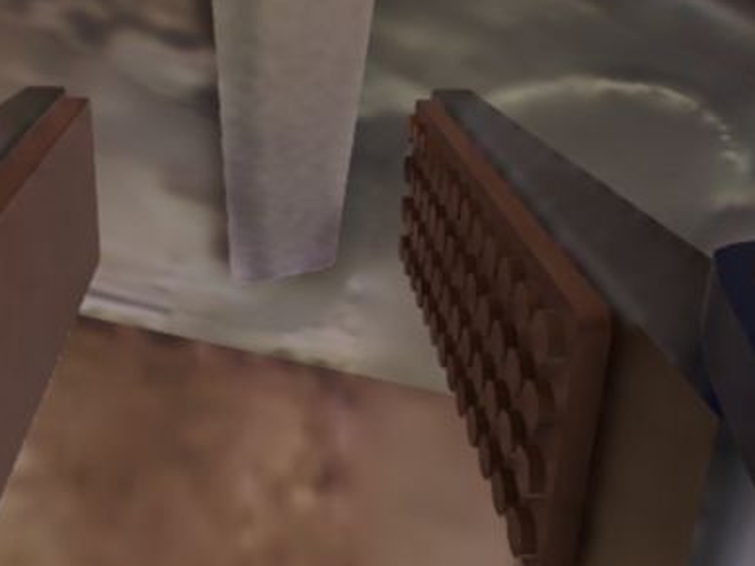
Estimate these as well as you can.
lateral correction for the spot at <119, 440>:
Left.
wrist-cam vertical offset from the gripper's centerline to the spot at <119, 440>:
Down: 9.2 cm.
the spot at <119, 440> forward distance from tips along the gripper's axis:
8.1 cm.
